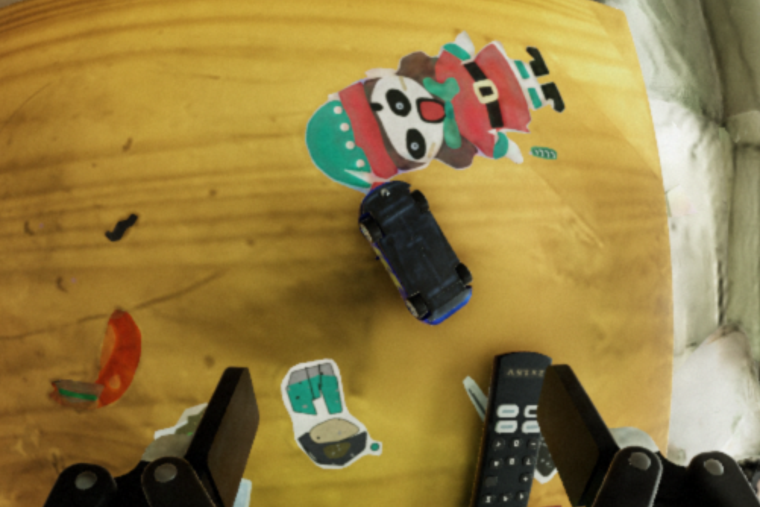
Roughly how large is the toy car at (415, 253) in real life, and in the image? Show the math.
Real span ≈ 7.0 cm
Edges: (376, 187), (451, 314)
Span in pixels = √((451 − 376)² + (314 − 187)²) = 147 px
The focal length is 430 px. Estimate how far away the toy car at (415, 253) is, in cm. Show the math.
Distance = focal length × real span ÷ span in pixels = 430 × 7.0 ÷ 147 = 20.5 cm
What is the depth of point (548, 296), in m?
0.240
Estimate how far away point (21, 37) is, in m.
0.175
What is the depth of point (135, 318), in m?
0.193
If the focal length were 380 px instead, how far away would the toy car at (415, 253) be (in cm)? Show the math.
Distance = focal length × real span ÷ span in pixels = 380 × 7.0 ÷ 147 = 18.1 cm
